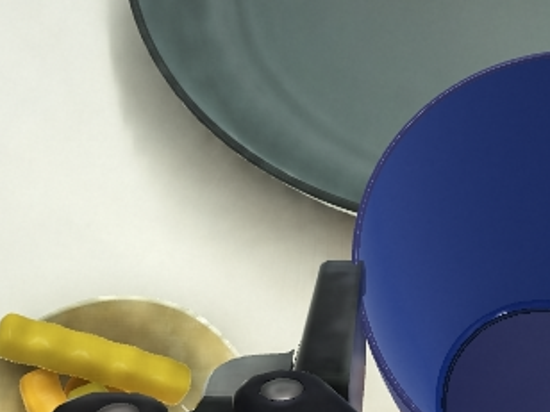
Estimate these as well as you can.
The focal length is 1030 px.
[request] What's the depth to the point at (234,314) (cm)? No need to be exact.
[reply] 33
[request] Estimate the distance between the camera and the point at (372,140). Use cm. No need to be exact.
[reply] 35
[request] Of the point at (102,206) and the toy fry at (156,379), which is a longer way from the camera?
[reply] point at (102,206)
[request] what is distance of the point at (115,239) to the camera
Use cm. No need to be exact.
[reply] 35
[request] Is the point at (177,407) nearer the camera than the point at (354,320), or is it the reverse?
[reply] point at (354,320)
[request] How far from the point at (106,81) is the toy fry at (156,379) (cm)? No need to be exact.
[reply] 13
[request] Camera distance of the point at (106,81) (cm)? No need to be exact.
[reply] 38
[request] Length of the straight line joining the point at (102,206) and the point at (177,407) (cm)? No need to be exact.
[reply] 8
